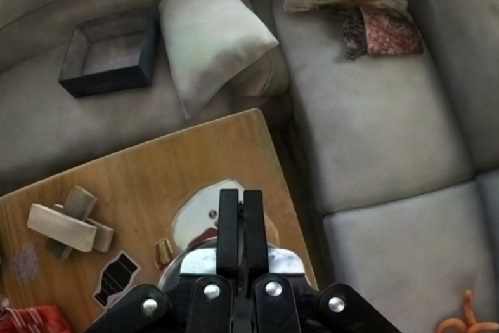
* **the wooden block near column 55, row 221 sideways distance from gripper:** left: 175 mm
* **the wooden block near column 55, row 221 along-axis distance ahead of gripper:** 75 mm
